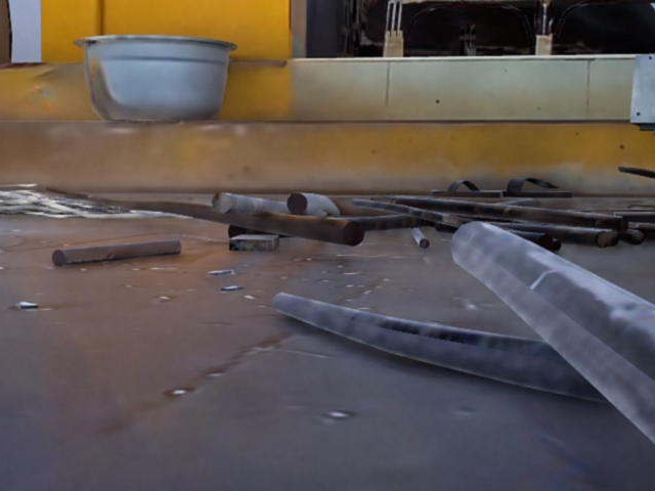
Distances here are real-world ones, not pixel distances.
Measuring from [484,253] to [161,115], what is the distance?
2.276 meters

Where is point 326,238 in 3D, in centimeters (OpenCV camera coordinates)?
(-0.1, -0.7, 102.7)

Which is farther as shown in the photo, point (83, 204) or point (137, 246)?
point (83, 204)

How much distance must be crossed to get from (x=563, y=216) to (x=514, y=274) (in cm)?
95.7

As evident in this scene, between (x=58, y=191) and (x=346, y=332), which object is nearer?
(x=346, y=332)

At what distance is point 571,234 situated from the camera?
4.109ft

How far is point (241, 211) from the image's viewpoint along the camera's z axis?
1021 mm

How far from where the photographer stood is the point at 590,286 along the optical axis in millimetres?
336

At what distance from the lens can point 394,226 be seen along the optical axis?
65.07 inches

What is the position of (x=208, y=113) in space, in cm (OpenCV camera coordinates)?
(-34.8, -38.7, 276.7)

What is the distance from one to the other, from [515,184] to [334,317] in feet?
6.607

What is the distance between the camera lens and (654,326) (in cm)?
26.6

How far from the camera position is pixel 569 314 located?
12.77 inches

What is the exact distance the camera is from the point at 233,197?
955mm

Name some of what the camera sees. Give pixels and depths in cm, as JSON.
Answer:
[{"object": "pale blue bowl", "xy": [142, 68], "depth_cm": 262.4}, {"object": "short rod", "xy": [83, 256], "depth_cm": 91.7}, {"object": "long curved rod", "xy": [442, 348], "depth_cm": 40.9}, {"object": "thin dark rod", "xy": [351, 238], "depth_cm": 99.3}]

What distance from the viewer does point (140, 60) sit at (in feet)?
8.601

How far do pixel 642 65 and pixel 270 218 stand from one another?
486 millimetres

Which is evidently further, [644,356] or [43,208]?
[43,208]
